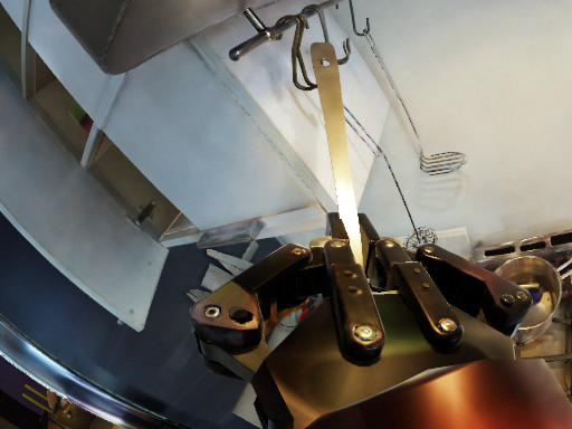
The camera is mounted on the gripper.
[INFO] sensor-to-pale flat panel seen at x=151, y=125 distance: 365mm
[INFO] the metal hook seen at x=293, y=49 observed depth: 215mm
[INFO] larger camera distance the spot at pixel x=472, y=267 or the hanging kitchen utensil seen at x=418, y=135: the hanging kitchen utensil seen at x=418, y=135
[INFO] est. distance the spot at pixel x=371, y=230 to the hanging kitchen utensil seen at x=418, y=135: 375mm
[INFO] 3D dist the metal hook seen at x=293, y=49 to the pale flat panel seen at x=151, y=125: 248mm
